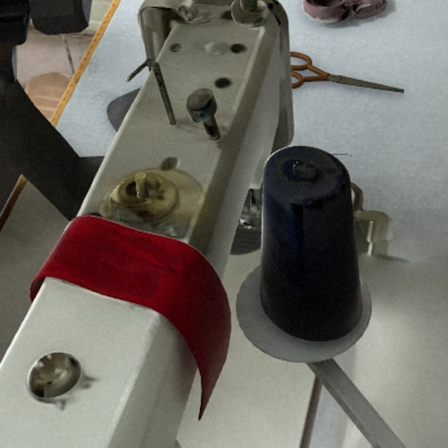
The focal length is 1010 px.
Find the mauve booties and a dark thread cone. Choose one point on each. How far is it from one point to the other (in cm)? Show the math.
Mauve booties: pixel (372, 2), depth ≈ 108.5 cm
Dark thread cone: pixel (313, 180), depth ≈ 55.9 cm
Offset in the image plane ≈ 21.2 cm
Depth offset = 108.5 - 55.9 = 52.6 cm
Straight-line distance = √(offset in the image plane² + depth offset²) = √(21.2² + 52.6²) = 56.7 cm
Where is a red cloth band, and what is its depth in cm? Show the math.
Location: (165, 284)
Edge pixels: (59, 238), (226, 354)
Span in the image = √((226 - 59)² + (354 - 238)²) = 203 px
True span ≈ 12.0 cm
Depth = focal length · true span / span in the image = 1010 · 12.0 / 203 = 59.7 cm
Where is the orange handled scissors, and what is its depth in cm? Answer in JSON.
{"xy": [325, 75], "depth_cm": 101.8}
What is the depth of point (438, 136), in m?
0.963
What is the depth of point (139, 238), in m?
0.578
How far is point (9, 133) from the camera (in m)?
0.851
